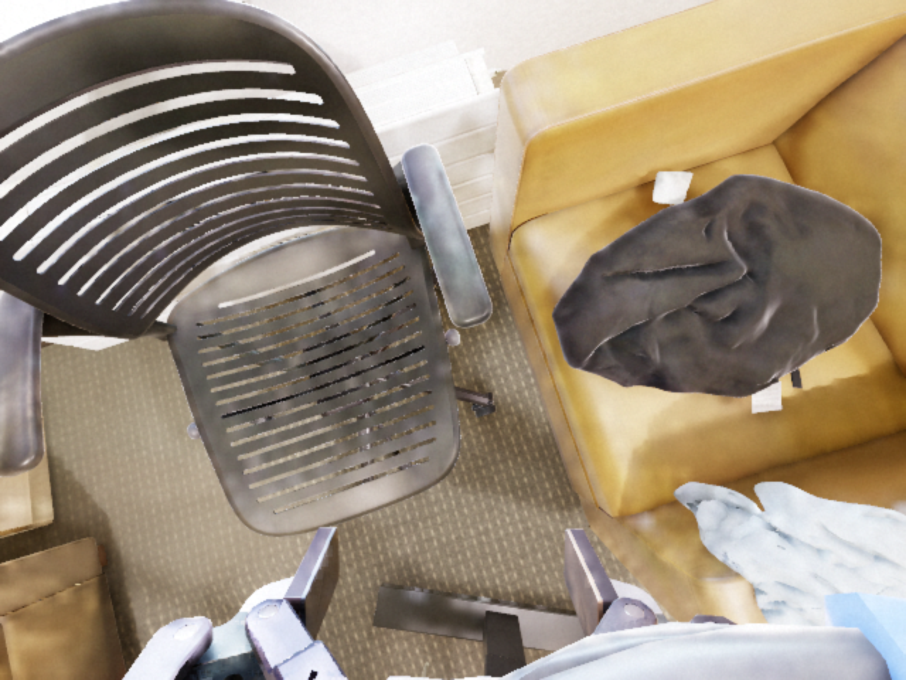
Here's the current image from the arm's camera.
[request] As the gripper's camera sees it, which way, up or down, to aim at the point at (820, 611)?
[reply] Down
[request] how far left right up down to get on the point at (329, 82)
Report lengths in metres. Round it.
[reply] Left by 0.12m, then up by 0.29m
[request] In this camera frame, is the point at (353, 104) above or below where the gripper is pointing, i.e. should it move up or down?
[reply] Up
[request] Left or right: which way must the jaws travel to line up with the point at (820, 611)?
[reply] Right
[request] How far ahead along the tool axis is the point at (329, 82) from the TCP? Report lengths in metres. Round it.
[reply] 0.27m
[request] The point at (353, 104), left or right of the fingertips, and how much? Report lengths in metres. Round it.
[reply] Left by 0.10m
